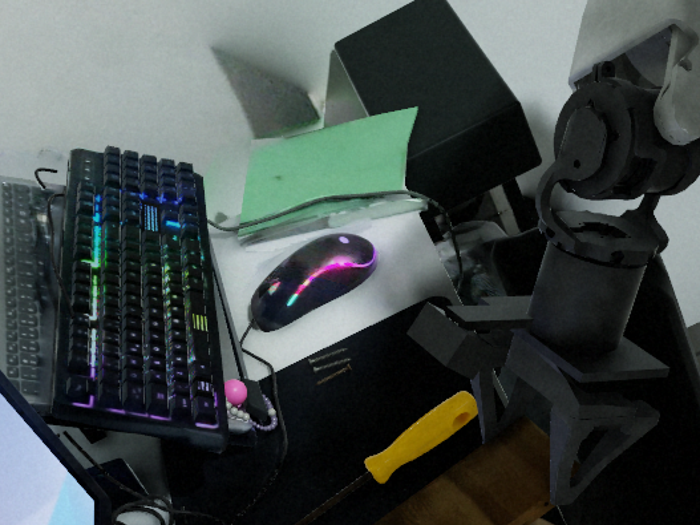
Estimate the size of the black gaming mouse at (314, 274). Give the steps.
Real span ≈ 13.8 cm
Edges: (251, 308), (373, 243)
Span in the image = √((373 - 251)² + (308 - 243)²) = 138 px
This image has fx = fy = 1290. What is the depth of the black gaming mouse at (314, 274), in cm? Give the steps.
Depth = focal length × real span / span in the image = 1290 × 13.8 / 138 = 129.0 cm
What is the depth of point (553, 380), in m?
0.75
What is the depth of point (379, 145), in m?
1.41
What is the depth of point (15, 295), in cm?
122.9
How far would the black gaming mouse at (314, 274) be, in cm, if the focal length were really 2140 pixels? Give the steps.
Depth = focal length × real span / span in the image = 2140 × 13.8 / 138 = 214.0 cm
